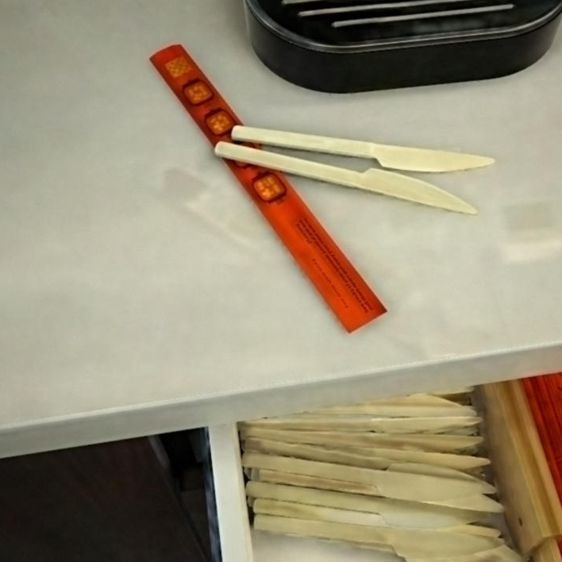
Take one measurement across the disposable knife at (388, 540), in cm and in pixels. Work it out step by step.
Physical size ≈ 13.9 cm
Endpoints: (254, 528), (486, 550)
Size in the image = √((486 − 254)² + (550 − 528)²) = 233 px
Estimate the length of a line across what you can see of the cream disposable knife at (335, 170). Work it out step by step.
Physical size ≈ 14.2 cm
Endpoints: (217, 143), (465, 201)
Size in the image = √((465 − 217)² + (201 − 143)²) = 255 px
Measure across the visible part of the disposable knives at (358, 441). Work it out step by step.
Physical size ≈ 13.9 cm
Endpoints: (240, 436), (464, 447)
Size in the image = √((464 − 240)² + (447 − 436)²) = 224 px
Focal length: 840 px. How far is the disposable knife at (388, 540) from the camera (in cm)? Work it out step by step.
Depth = focal length × physical size / size in the image = 840 × 13.9 / 233 = 50.1 cm
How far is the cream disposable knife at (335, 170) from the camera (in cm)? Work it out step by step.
Depth = focal length × physical size / size in the image = 840 × 14.2 / 255 = 46.8 cm
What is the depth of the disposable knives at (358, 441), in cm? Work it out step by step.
Depth = focal length × physical size / size in the image = 840 × 13.9 / 224 = 52.1 cm
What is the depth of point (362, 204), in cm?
46.5
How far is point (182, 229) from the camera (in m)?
0.457
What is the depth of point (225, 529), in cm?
43.7
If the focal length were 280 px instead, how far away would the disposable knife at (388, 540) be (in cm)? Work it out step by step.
Depth = focal length × physical size / size in the image = 280 × 13.9 / 233 = 16.7 cm
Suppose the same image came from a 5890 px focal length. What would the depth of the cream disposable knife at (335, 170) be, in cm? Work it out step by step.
Depth = focal length × physical size / size in the image = 5890 × 14.2 / 255 = 328.0 cm
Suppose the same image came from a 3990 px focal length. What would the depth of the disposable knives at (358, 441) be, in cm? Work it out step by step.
Depth = focal length × physical size / size in the image = 3990 × 13.9 / 224 = 247.6 cm
